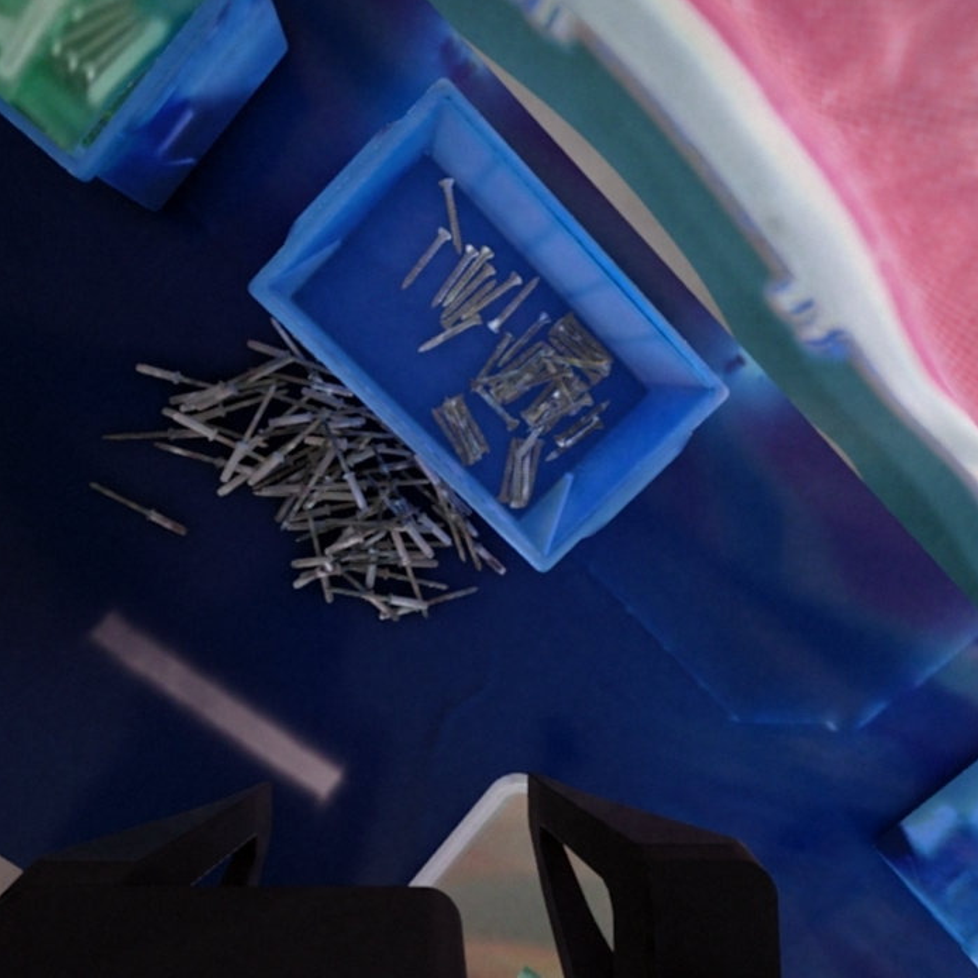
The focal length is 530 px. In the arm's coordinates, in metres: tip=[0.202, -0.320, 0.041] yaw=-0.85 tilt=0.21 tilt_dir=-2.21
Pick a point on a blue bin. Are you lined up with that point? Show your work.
Blue bin: at (351, 227)
Spot straight below the gripper: (396, 630)
Error right in the image ≈ -0.018 m
Error up in the image ≈ 0.180 m
Image right, in the arm's axes = (cos(yaw), sin(yaw)) = (cos(-0.85), sin(-0.85)) = (0.660, -0.751)
Image up, in the arm's axes = (-sin(yaw), cos(yaw)) = (0.751, 0.660)
Move = error right · image right + error up · image up = -0.018 · (0.660, -0.751) + 0.180 · (0.751, 0.660) = (0.123, 0.132) m
New position = tip + move = (0.202, -0.320) + (0.123, 0.132) = (0.325, -0.188) m
Distance to move = √(0.123² + 0.132²) = 0.180 m
Lined up (within 0.02 m)? 0.180 ≥ 0.02, so no
